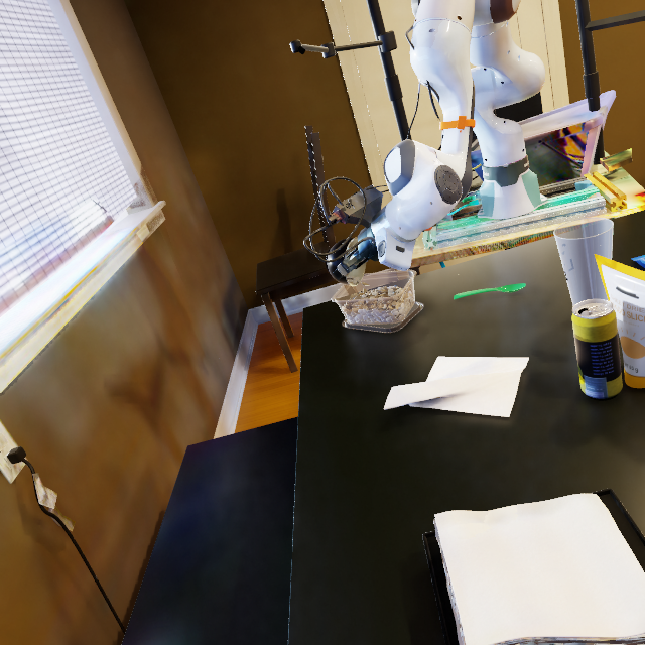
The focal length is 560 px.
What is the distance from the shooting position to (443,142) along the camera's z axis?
1.12 m

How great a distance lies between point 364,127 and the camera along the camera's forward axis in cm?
293.6

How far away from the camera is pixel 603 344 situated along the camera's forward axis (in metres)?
0.77

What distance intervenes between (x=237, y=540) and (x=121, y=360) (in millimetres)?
734

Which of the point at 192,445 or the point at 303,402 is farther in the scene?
the point at 192,445

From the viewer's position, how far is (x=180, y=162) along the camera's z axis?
9.412 ft

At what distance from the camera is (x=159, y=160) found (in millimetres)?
2552

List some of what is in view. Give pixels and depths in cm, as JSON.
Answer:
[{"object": "yellow black drink can", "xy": [606, 352], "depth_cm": 77.9}, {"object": "clear container", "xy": [362, 308], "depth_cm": 123.6}, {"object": "white napkin", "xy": [484, 374], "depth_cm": 92.9}]

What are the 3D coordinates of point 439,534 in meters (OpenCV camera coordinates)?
(0.125, 0.225, 0.590)

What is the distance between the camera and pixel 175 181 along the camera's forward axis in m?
2.70

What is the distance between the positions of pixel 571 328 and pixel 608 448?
32.7 centimetres

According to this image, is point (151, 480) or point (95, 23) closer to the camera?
point (151, 480)

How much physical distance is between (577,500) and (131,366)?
4.751 feet

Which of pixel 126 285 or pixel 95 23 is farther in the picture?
pixel 95 23

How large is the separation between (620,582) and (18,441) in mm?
1128

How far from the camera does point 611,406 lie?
31.77 inches

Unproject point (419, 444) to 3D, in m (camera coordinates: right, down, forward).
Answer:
(0.150, 0.189, 0.860)

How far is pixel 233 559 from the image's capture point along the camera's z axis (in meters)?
1.17
